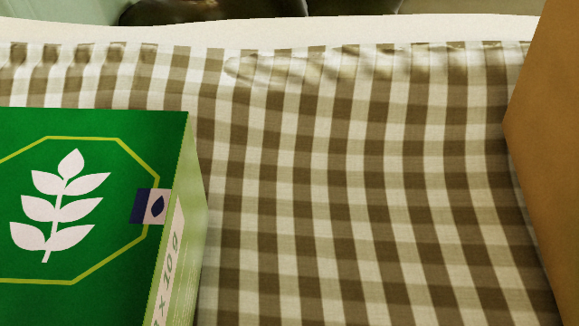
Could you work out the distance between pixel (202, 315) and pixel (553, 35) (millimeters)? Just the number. 186
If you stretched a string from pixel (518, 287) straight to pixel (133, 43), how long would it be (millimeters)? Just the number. 251
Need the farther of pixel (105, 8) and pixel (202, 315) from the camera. pixel (105, 8)
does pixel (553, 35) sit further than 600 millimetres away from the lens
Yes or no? No
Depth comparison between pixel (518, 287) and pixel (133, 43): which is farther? pixel (133, 43)
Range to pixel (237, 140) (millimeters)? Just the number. 308
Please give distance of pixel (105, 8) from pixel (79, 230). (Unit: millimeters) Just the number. 1115
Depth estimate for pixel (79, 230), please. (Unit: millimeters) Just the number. 192
